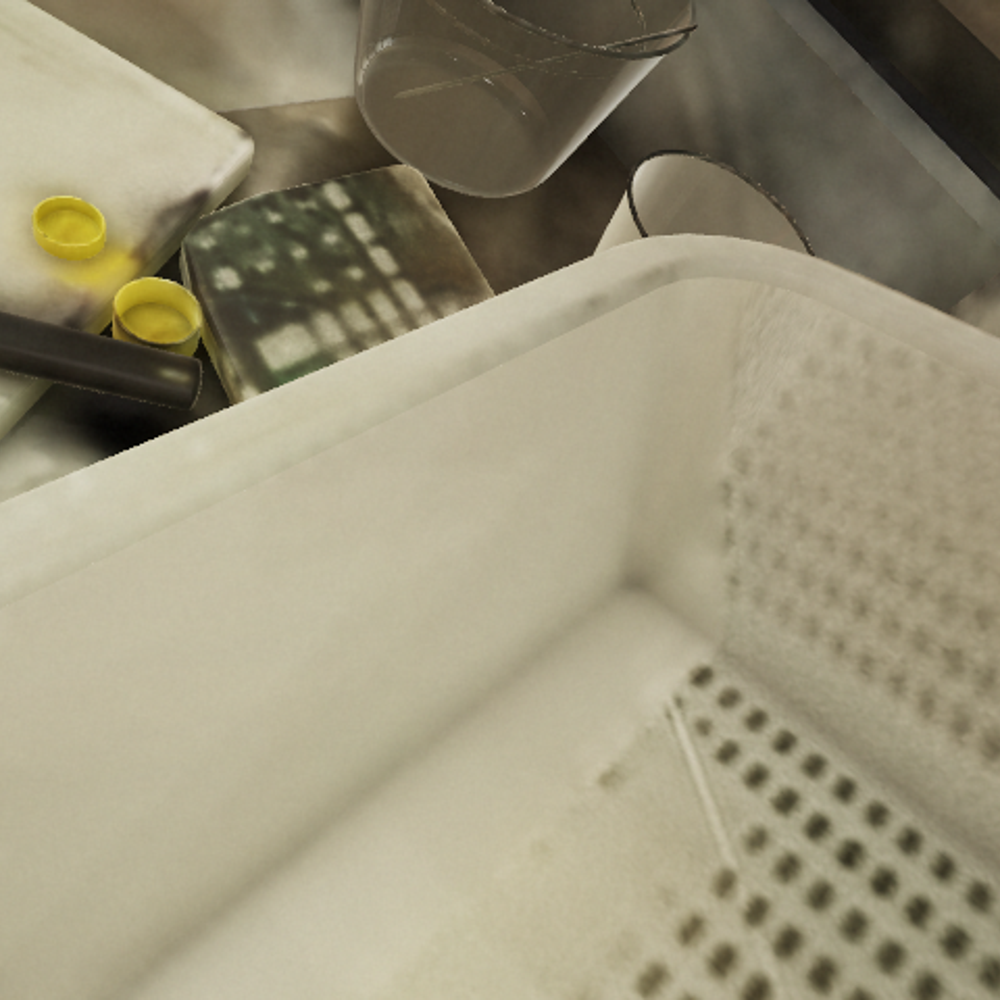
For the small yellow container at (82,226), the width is 28 mm.
